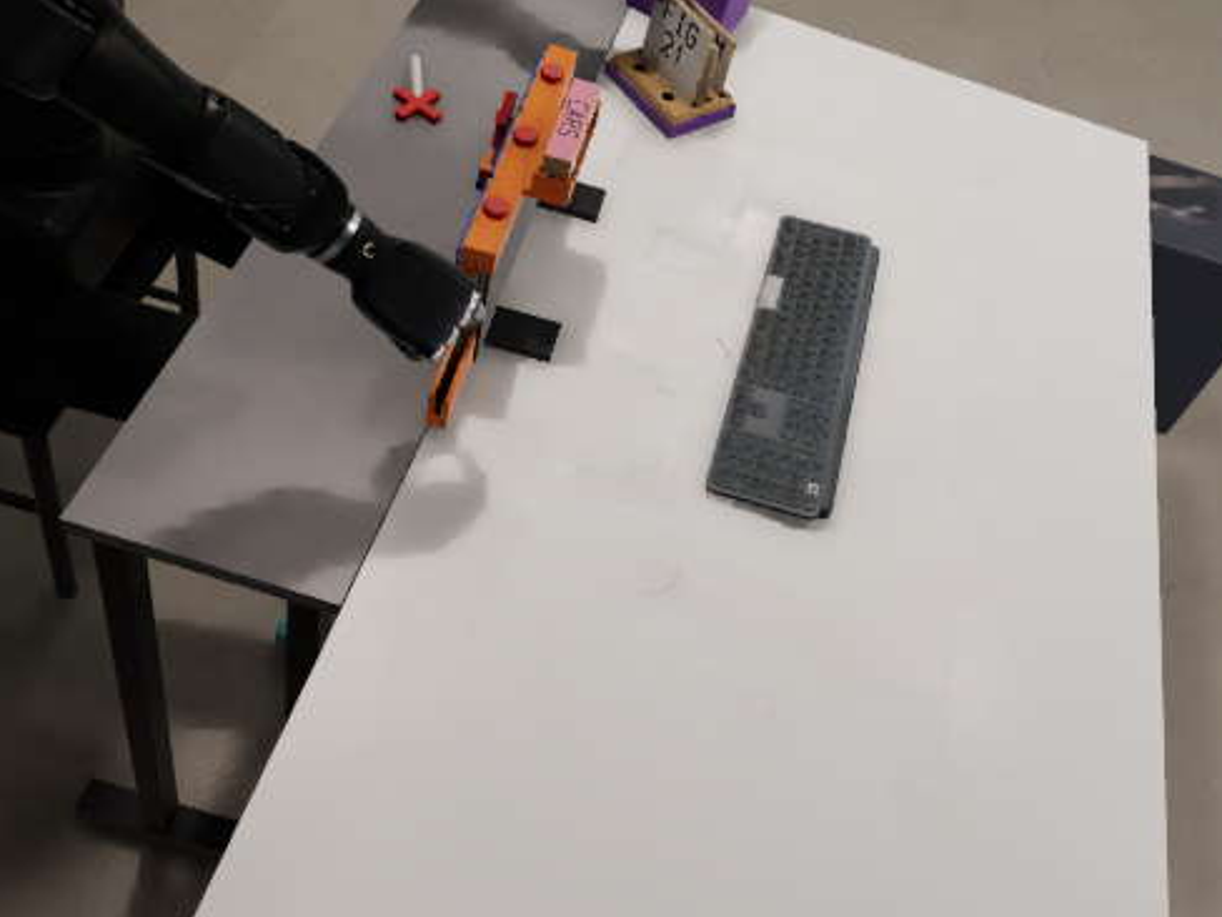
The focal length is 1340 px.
Of the bar and the keyboard, the one farther from the camera is the keyboard.
From the image, the width of the keyboard is estimated at 13 cm.
Between the tile located at (679, 56) and the panel located at (522, 144), the lens is nearest to the panel.
